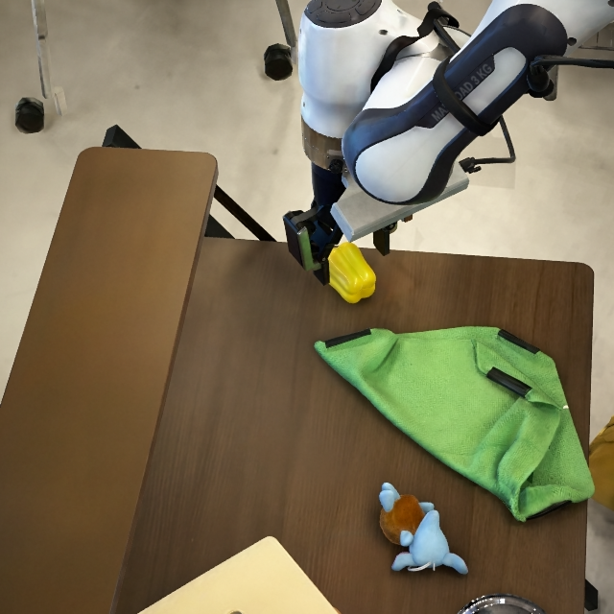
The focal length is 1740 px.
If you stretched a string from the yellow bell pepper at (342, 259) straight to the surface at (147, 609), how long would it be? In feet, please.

1.6 feet

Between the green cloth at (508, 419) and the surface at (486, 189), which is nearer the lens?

The green cloth at (508, 419)

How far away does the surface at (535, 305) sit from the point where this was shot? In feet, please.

6.0 feet

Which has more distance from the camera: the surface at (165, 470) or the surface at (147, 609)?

The surface at (165, 470)

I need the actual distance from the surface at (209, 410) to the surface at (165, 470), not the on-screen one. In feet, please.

0.3 feet

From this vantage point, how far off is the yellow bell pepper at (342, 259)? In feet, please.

6.0 feet

